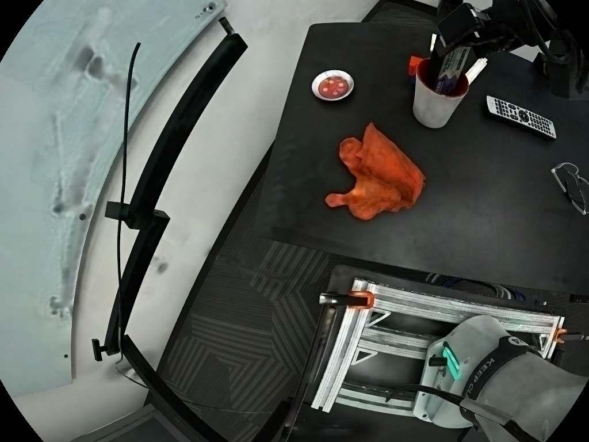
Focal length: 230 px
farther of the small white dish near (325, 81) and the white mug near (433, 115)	small white dish
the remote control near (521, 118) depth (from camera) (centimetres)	27.2
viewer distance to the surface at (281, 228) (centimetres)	41.8
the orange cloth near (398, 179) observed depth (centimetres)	34.2
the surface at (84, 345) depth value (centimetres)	66.5
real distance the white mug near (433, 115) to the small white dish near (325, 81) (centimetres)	23.9
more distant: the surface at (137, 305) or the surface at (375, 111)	surface at (137, 305)
